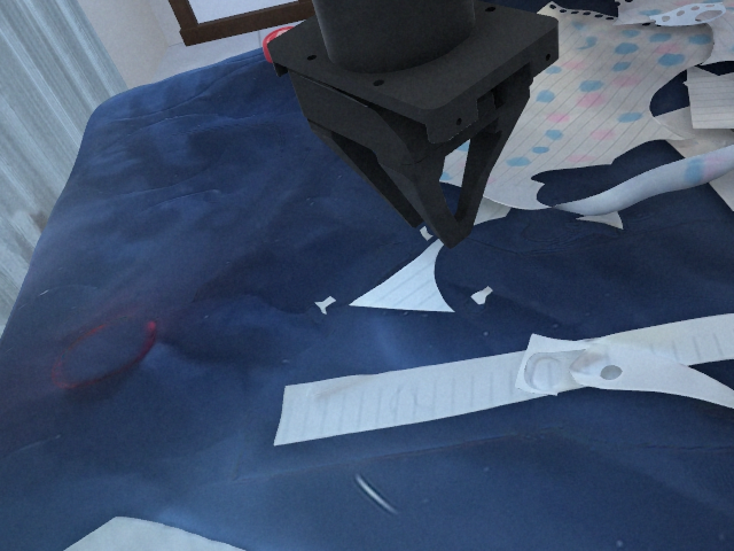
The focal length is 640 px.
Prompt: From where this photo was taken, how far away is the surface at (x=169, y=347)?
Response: 0.322 m.

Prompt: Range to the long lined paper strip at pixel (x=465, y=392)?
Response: 0.260 m.

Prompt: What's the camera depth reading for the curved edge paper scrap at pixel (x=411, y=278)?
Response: 0.312 m.

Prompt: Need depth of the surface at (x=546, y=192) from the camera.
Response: 0.336 m.

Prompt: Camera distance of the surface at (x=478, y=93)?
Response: 0.210 m.

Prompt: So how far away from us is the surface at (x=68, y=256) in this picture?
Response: 0.397 m.

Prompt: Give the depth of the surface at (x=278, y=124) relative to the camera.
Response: 0.448 m.

